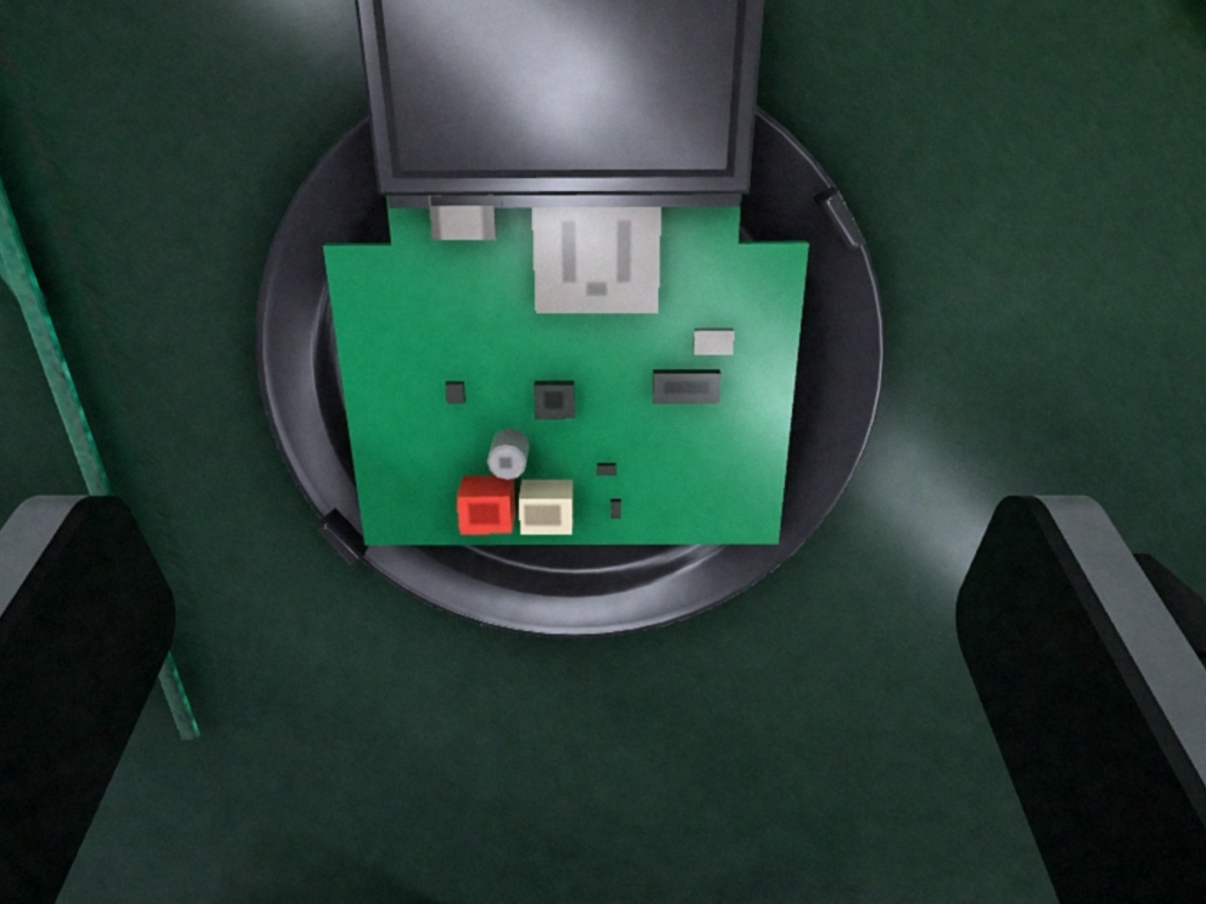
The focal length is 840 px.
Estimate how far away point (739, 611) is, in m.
0.145
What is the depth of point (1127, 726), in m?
0.062
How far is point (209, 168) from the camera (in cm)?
11.5
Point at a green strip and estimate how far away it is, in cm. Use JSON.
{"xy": [6, 239], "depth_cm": 11.4}
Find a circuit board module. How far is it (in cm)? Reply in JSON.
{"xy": [542, 447], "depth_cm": 11.6}
